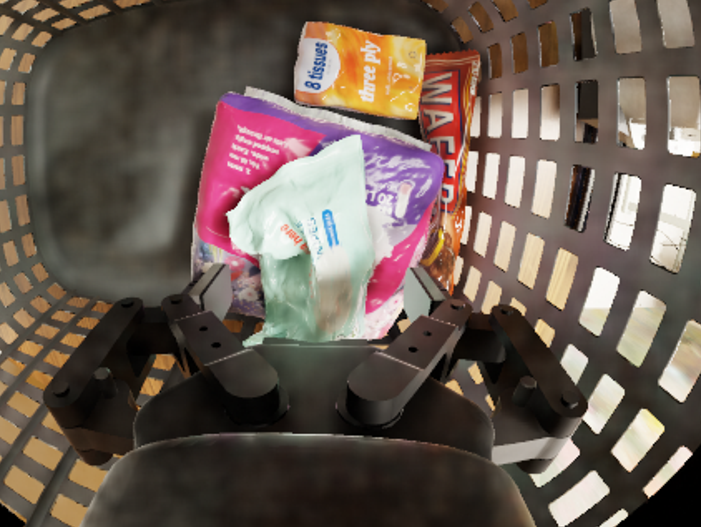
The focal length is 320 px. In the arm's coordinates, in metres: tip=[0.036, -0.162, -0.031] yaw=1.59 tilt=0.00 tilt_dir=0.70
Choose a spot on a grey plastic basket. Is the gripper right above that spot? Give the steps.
Grey plastic basket: pixel (123, 132)
Where the gripper would land: (318, 269)
Gap right in the picture ~ -0.152 m
Gap up in the picture ~ 0.080 m
Picture right, in the arm's axes = (cos(yaw), sin(yaw)) = (cos(1.59), sin(1.59)) = (-0.019, 1.000)
Picture up, in the arm's axes = (-sin(yaw), cos(yaw)) = (-1.000, -0.019)
Move = gap right * picture right + gap up * picture up = -0.152 * (-0.019, 1.000) + 0.080 * (-1.000, -0.019) = (-0.077, -0.154) m
Goal = tip + move = (0.036, -0.162) + (-0.077, -0.154) = (-0.041, -0.316) m
Distance to move = sqrt((-0.077)**2 + (-0.154)**2) = 0.172 m
Lined up (within 0.02 m)? 0.172 >= 0.02, so no
